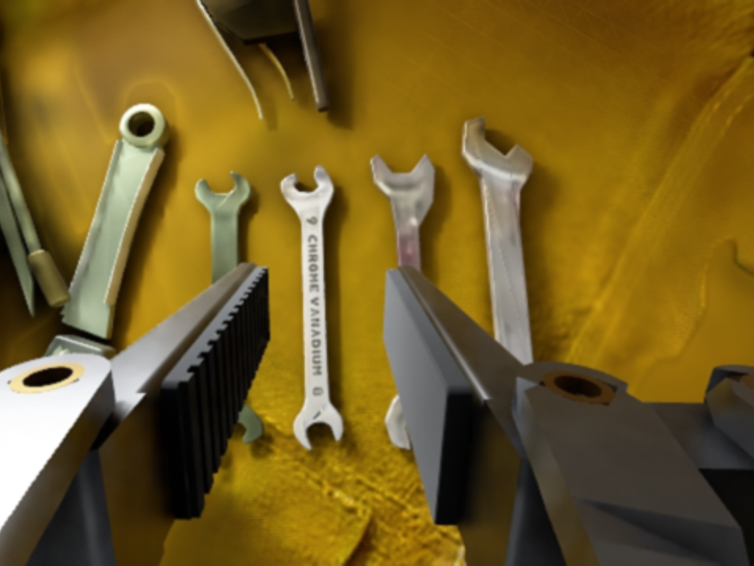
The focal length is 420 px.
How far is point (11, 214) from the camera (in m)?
0.167
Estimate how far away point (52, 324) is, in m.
0.180
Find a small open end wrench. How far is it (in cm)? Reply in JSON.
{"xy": [223, 203], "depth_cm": 18.2}
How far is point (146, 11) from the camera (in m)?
0.199
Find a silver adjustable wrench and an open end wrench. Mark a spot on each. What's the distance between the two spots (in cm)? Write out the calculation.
Silver adjustable wrench: at (121, 184), depth ≈ 18.2 cm
Open end wrench: at (413, 206), depth ≈ 18.1 cm
Gap in the image plane ≈ 12.8 cm
Depth gap = 18.2 − 18.1 = 0.1 cm
Total distance = √(gap in the image plane² + depth gap²) = √(12.8² + 0.1²) = 12.8 cm
